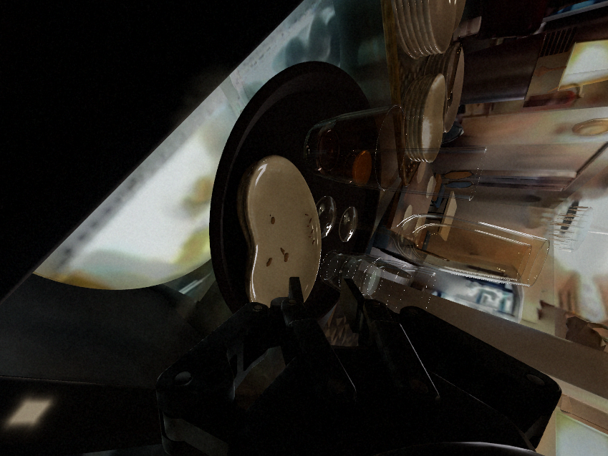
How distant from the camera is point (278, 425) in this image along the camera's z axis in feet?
0.18

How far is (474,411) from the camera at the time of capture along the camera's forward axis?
0.217 feet

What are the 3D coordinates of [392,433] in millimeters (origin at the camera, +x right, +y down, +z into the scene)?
(23, 55, 57)

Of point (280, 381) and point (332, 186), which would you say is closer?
point (280, 381)

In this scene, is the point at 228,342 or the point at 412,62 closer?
the point at 228,342

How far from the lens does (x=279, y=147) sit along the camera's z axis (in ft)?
0.83

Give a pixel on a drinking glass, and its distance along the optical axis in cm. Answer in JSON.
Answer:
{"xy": [328, 144], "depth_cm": 25.1}

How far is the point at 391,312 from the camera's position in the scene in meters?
0.13

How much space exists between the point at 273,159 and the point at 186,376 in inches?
7.24

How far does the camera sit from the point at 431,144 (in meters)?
0.56

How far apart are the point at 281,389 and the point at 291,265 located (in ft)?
0.72

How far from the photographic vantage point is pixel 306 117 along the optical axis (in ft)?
0.90

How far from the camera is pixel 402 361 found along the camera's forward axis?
75 mm

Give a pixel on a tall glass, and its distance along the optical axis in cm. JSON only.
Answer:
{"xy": [447, 180], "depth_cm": 27.7}

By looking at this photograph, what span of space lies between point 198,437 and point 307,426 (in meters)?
0.03

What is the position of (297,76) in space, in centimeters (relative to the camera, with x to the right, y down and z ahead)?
(-0.8, -14.5, 23.0)

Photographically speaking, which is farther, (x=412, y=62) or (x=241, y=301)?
(x=412, y=62)

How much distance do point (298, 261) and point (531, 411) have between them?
240 millimetres

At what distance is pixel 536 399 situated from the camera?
73mm
